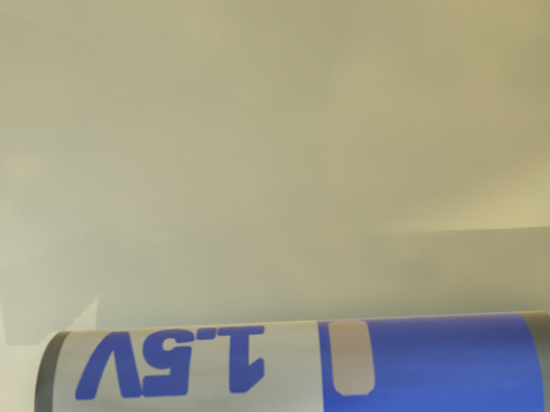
Seen from the camera, the blue-white battery at x=263, y=403 lies at a depth of seven centimetres.
In the real scene, the point at x=491, y=316 and the blue-white battery at x=263, y=403 are separated by two centimetres, point to point.
The distance from the camera to the point at x=491, y=316 comes out to seven centimetres.
The real-world distance between the point at x=516, y=389 and the point at x=290, y=390 is approximately two centimetres.
The distance from the camera to the point at x=422, y=391 comes out to seven centimetres.
